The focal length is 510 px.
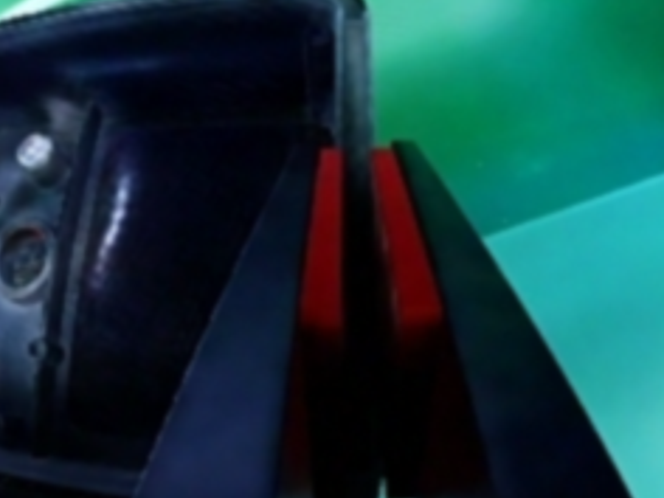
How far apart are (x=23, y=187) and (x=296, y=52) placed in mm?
72

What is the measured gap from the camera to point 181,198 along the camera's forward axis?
0.102m

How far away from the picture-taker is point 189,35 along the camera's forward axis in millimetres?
90

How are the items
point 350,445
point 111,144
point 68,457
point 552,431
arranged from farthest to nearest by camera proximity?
1. point 111,144
2. point 68,457
3. point 350,445
4. point 552,431

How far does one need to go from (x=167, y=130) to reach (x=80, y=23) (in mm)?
32

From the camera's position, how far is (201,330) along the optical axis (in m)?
0.092

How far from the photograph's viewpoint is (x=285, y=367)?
29 millimetres

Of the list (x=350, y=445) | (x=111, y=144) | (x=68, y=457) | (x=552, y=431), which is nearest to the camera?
(x=552, y=431)

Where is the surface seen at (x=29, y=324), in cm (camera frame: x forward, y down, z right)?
(9.4, 1.6, -6.5)

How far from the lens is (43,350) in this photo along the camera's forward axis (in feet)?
0.279

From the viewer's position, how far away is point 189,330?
0.092 m

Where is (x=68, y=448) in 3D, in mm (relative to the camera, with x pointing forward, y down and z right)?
(85, 39, -52)

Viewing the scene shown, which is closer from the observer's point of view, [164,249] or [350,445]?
[350,445]

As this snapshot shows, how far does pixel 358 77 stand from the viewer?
0.077 metres

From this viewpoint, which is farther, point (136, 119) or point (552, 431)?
point (136, 119)

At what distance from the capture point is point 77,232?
10.1 cm

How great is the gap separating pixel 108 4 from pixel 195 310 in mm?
63

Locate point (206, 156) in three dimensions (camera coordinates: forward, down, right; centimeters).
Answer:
(10.6, -2.0, -2.7)

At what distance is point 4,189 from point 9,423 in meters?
0.057

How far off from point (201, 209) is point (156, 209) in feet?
0.033

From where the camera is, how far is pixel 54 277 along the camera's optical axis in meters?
0.092

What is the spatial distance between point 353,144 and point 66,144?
78mm
